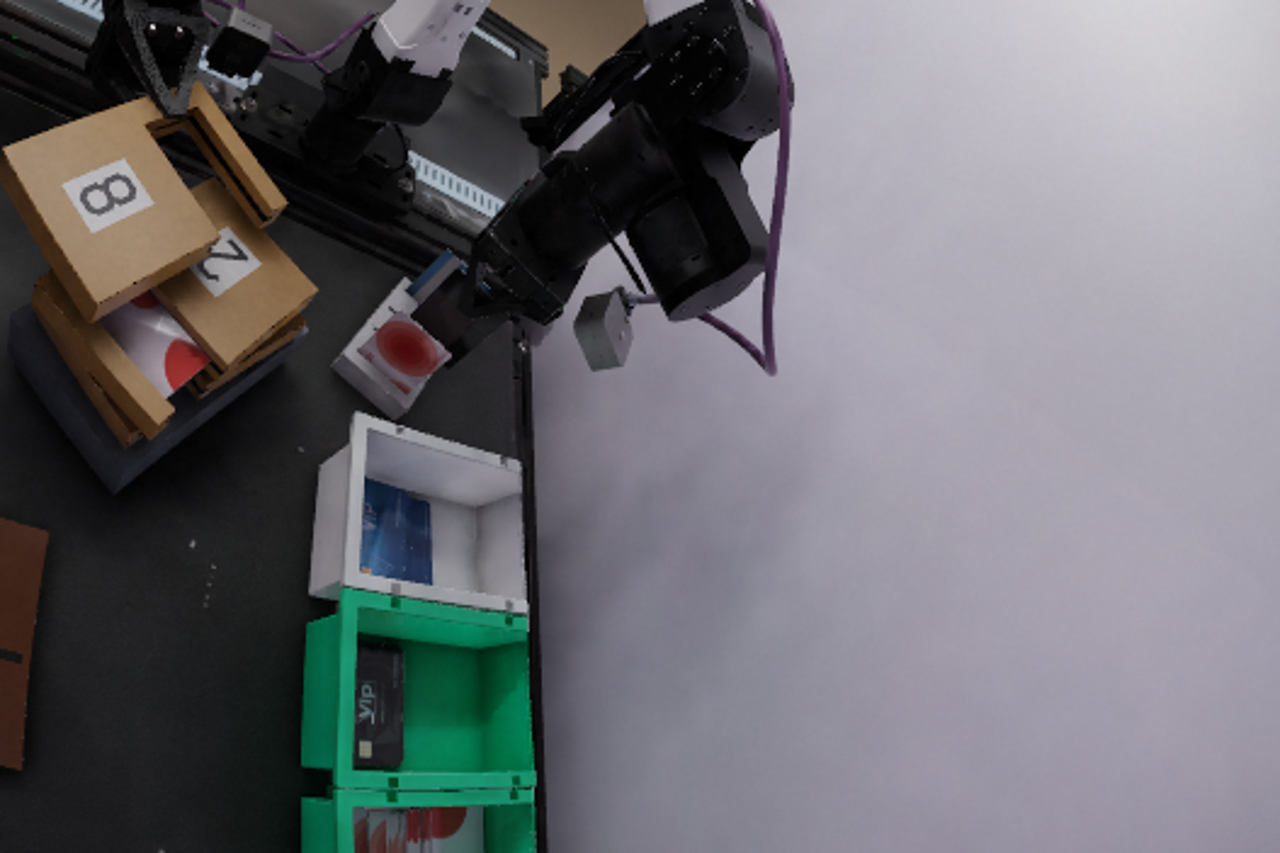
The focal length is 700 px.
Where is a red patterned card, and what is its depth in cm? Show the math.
Pixel: (401, 358)
Edges: (380, 328), (428, 376)
Span in pixels = √((428 - 380)² + (376 - 328)²) = 68 px
Real span ≈ 5.3 cm
Distance = focal length · real span / span in pixels = 700 · 5.3 / 68 = 54.6 cm
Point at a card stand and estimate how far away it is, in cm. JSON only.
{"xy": [355, 365], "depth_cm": 54.3}
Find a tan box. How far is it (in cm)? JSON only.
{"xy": [105, 168], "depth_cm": 34.2}
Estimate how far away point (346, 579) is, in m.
0.387
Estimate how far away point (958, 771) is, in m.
0.295
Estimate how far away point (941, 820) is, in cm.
28.8
